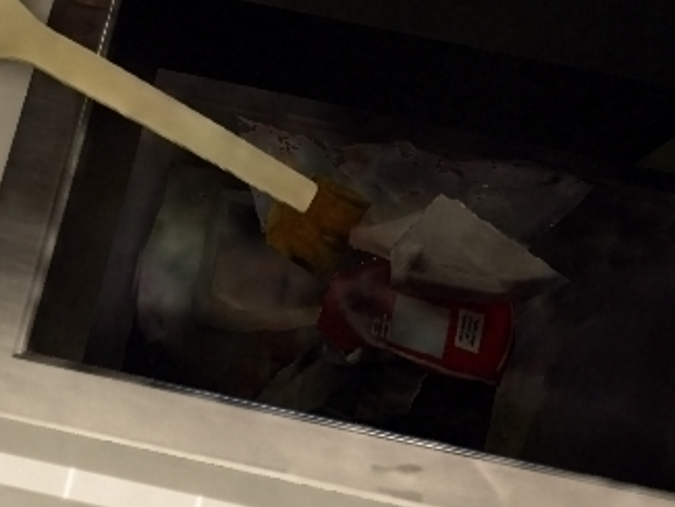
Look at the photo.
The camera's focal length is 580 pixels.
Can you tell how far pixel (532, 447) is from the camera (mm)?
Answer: 607
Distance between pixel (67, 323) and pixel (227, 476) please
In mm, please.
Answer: 74
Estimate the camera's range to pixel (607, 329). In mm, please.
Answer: 555
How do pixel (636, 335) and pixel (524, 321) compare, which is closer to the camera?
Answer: pixel (636, 335)
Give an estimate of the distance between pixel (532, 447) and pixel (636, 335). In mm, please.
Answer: 167
